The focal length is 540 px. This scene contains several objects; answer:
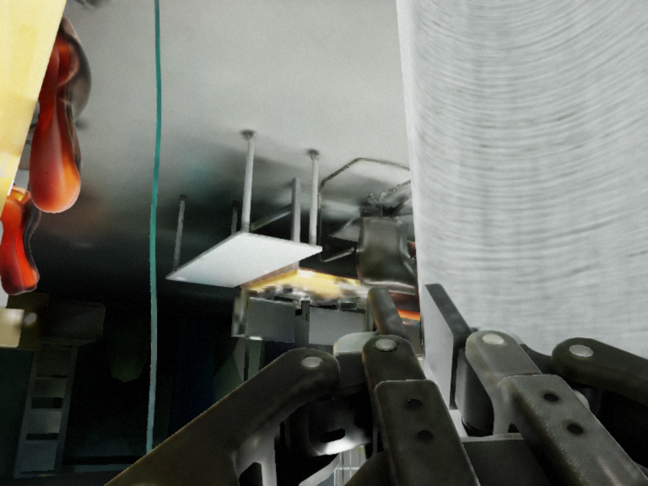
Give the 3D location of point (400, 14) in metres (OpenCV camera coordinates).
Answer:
(0.024, -0.071, 0.169)

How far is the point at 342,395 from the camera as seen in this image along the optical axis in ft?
0.393

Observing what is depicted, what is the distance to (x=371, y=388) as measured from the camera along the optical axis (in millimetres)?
112

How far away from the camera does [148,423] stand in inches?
22.46

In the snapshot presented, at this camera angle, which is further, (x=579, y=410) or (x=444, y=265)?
(x=444, y=265)

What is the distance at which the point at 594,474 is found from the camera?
0.259 feet

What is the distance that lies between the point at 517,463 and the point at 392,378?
3.0 cm

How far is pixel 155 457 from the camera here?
0.091m

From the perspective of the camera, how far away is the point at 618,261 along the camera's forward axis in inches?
7.89

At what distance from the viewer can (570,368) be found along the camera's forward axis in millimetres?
118

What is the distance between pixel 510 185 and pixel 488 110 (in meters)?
0.035

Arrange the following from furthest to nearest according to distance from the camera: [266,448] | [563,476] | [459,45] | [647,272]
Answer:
[459,45] → [647,272] → [266,448] → [563,476]

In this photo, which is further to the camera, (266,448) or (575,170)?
(575,170)

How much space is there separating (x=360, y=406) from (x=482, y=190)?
0.450 ft

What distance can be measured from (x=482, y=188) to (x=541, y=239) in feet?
0.104

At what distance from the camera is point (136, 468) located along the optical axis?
0.089 meters

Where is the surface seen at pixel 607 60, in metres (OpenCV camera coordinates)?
(0.112, -0.072, 0.214)
